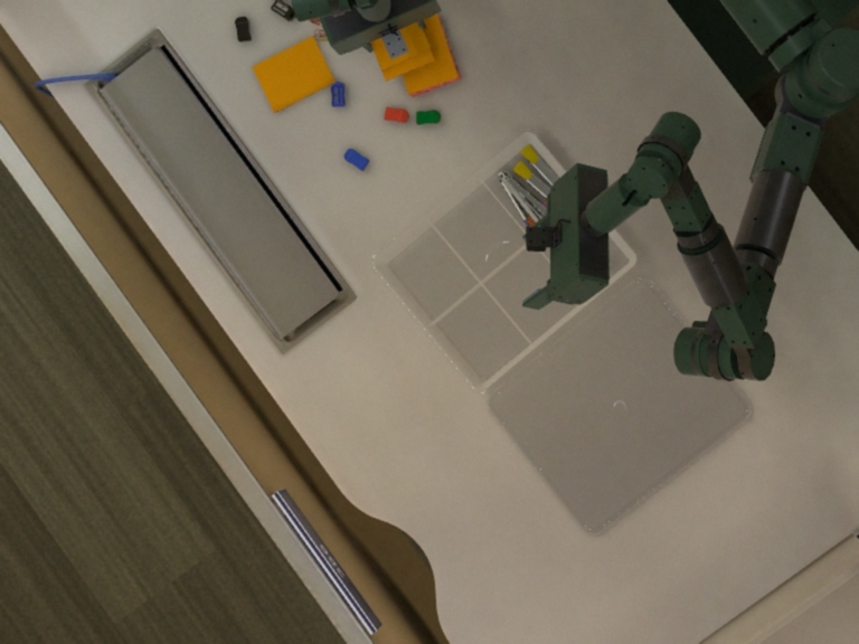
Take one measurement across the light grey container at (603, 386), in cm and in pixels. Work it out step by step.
Actual size ≈ 25.4 cm
Edge pixels: (563, 335), (673, 476)
Apparent size = √((673 - 563)² + (476 - 335)²) = 179 px
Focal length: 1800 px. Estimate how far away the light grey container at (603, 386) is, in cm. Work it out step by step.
Distance from the camera = focal length × actual size / apparent size = 1800 × 25.4 / 179 = 255.4 cm
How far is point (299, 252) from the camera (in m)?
2.63
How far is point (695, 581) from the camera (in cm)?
255.4
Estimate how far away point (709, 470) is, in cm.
255.5
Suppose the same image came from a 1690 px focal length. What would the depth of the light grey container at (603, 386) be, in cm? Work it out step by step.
Distance from the camera = focal length × actual size / apparent size = 1690 × 25.4 / 179 = 239.8 cm
